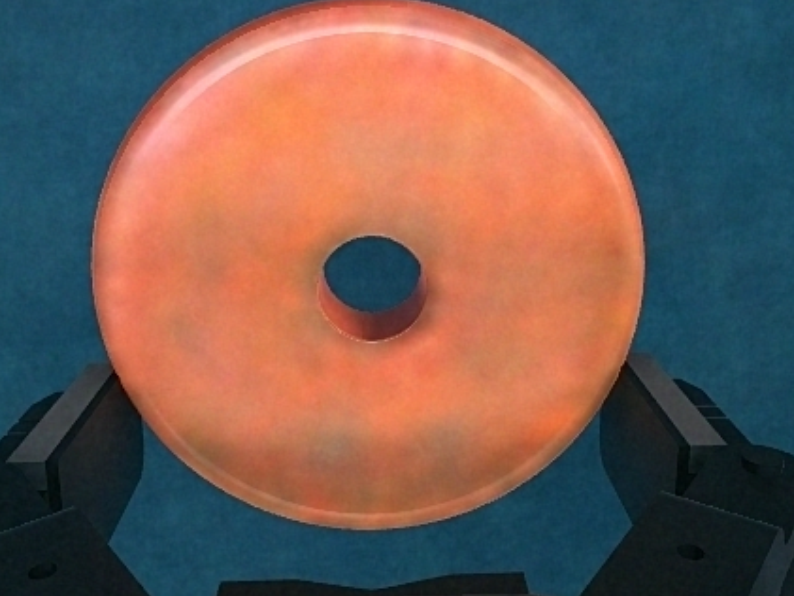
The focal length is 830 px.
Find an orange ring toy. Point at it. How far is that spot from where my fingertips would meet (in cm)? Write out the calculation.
Where the fingertips would meet: pixel (374, 398), depth ~ 15.1 cm
Orange ring toy: pixel (276, 134), depth ~ 12.4 cm
Ahead = object depth - fingertip depth = 12.4 - 15.1 = -2.7 cm
Right of the fingertips ~ -1.3 cm
Down from the fingertips ~ -4.5 cm
Total distance = sqrt(ahead**2 + right**2 + down**2) = sqrt((-2.7)**2 + (-1.3)**2 + (-4.5)**2) = 5.4 cm
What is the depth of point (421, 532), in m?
0.275
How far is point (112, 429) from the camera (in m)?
0.129
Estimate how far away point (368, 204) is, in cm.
12.7
